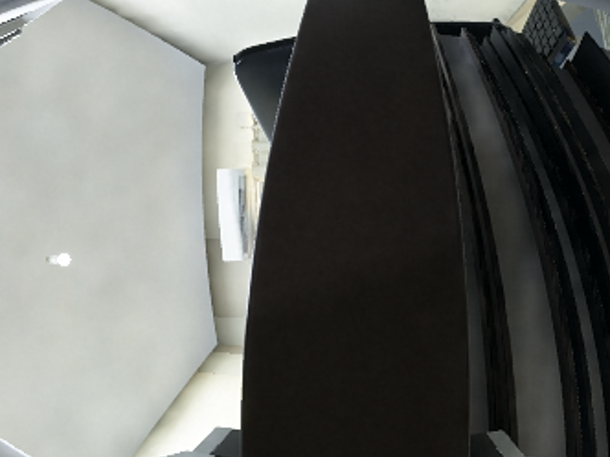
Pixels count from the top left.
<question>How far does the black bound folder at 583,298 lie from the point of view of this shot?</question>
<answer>around 98 millimeters</answer>
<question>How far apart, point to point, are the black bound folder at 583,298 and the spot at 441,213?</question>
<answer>around 85 millimeters</answer>
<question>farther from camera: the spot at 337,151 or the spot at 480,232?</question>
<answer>the spot at 480,232</answer>
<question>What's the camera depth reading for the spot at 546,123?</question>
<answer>around 136 millimeters</answer>
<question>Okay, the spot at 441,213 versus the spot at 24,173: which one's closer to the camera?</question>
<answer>the spot at 441,213</answer>
